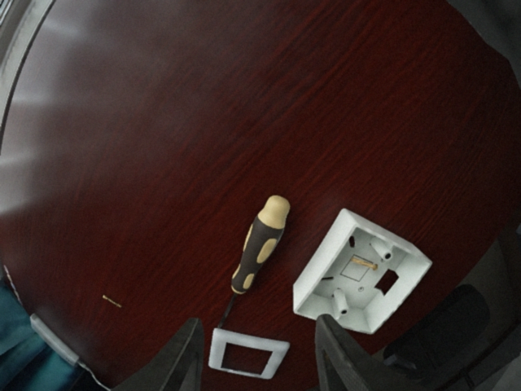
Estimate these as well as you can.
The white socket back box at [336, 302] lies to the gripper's right.
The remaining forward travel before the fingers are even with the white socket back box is 7.2 cm.
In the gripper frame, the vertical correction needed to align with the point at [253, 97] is 9.5 cm up.
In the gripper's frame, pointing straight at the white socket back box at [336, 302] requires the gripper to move down.
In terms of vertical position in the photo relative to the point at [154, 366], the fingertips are further up.
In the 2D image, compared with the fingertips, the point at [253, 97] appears higher.
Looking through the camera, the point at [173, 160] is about 17.5 cm away.
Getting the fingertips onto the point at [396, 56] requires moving 11.2 cm to the right, 13.8 cm up and 10.2 cm forward.
